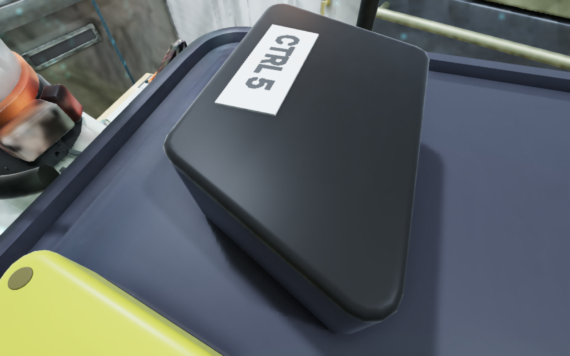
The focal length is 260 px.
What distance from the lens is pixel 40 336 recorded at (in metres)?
0.07

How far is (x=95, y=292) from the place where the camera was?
71 millimetres

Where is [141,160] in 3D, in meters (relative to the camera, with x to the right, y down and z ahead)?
(-0.090, -0.011, 0.166)

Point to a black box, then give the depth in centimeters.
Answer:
[338, 227], 8.0 centimeters

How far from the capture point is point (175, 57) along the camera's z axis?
0.717 ft

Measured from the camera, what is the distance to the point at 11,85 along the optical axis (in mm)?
195

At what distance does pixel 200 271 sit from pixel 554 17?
2.612 ft

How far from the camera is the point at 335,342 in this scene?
10.9cm

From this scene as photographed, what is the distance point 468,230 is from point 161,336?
0.14m

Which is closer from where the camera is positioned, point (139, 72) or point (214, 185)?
point (214, 185)

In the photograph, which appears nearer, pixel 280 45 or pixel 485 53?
pixel 280 45

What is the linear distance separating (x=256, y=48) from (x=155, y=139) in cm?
9.1

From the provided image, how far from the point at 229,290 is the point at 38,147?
0.19 metres

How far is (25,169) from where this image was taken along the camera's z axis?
206 mm

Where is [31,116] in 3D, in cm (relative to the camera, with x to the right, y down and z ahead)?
(-18.4, -4.5, 19.2)

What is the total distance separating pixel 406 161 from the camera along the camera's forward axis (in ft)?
0.31

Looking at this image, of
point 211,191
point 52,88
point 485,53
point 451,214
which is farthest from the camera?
point 485,53

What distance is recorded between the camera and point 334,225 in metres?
0.08
